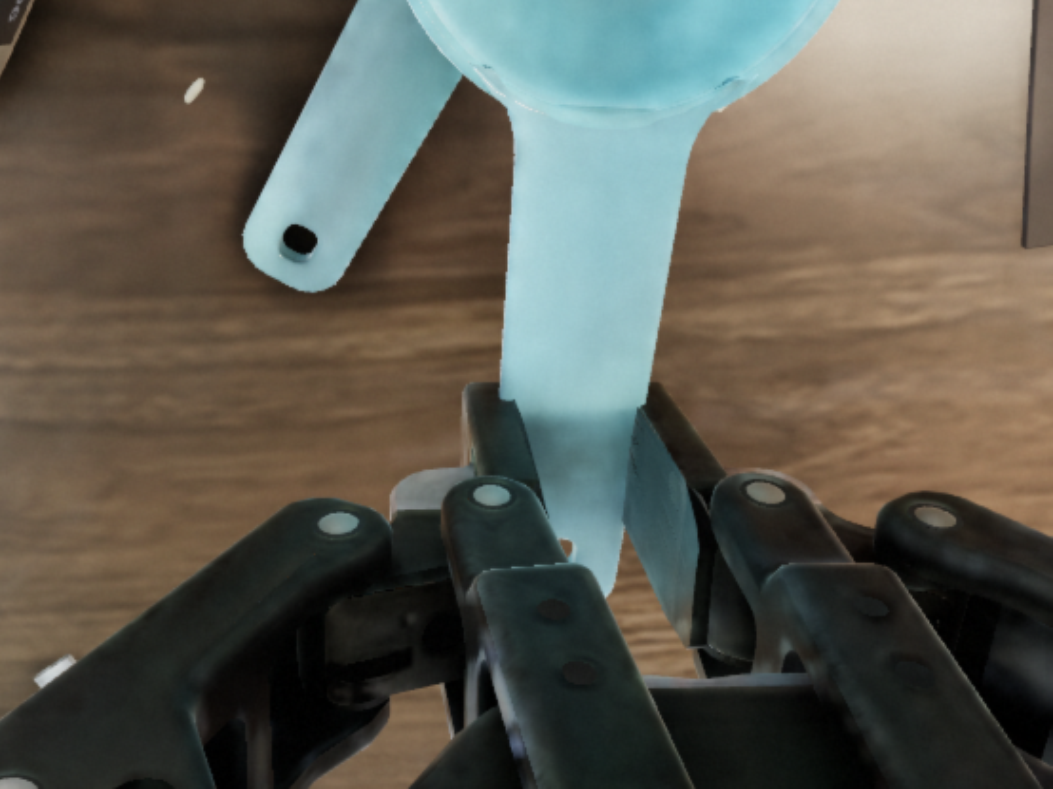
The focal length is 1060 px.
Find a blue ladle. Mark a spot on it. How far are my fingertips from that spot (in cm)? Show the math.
Where the fingertips would meet: at (559, 432), depth ≈ 17.2 cm
Blue ladle: at (335, 158), depth ≈ 20.2 cm
Forward = object depth - fingertip depth = 20.2 - 17.2 = 3.0 cm
Right of the fingertips ≈ -4.0 cm
Down from the fingertips ≈ -4.9 cm
Total distance = √(forward² + right² + down²) = √(3.0² + (-4.0)² + (-4.9)²) = 7.0 cm
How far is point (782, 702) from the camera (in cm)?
9.5
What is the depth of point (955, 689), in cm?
8.6
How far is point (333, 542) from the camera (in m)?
0.114
